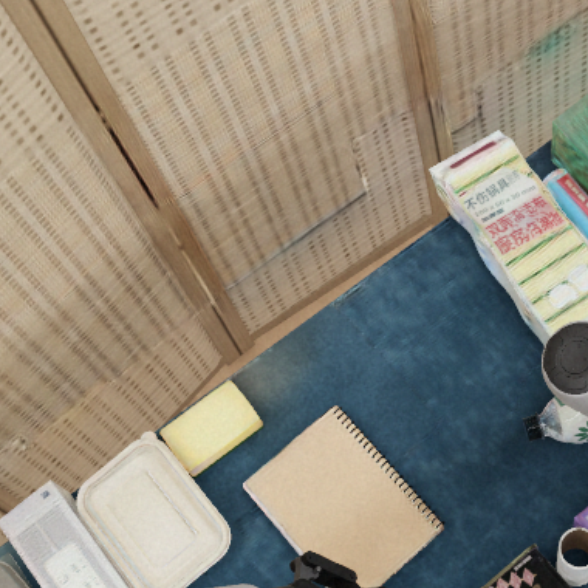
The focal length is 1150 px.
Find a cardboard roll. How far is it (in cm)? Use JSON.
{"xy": [576, 574], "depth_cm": 127.7}
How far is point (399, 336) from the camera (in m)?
1.478
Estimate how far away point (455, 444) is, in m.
1.416
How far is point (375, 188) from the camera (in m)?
2.137
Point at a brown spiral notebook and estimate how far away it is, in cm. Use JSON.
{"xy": [341, 472], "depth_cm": 139.7}
